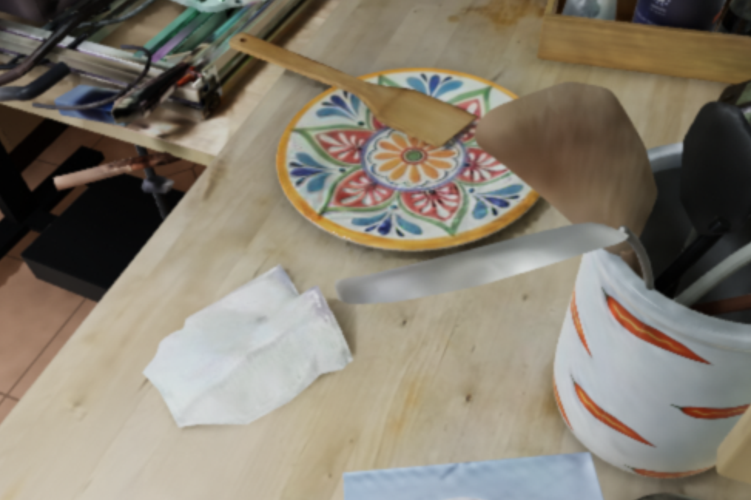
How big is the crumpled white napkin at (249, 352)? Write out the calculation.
Real size ≈ 14.3 cm
Edges: (165, 402), (328, 306)
Size in pixels = √((328 - 165)² + (402 - 306)²) = 189 px
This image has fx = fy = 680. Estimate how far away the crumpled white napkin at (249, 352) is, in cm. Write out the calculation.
Distance = focal length × real size / size in pixels = 680 × 14.3 / 189 = 51.4 cm
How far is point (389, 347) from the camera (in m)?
0.534
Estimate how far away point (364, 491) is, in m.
0.324
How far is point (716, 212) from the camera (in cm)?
38.1
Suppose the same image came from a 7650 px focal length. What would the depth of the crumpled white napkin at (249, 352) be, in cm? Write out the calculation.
Distance = focal length × real size / size in pixels = 7650 × 14.3 / 189 = 578.8 cm
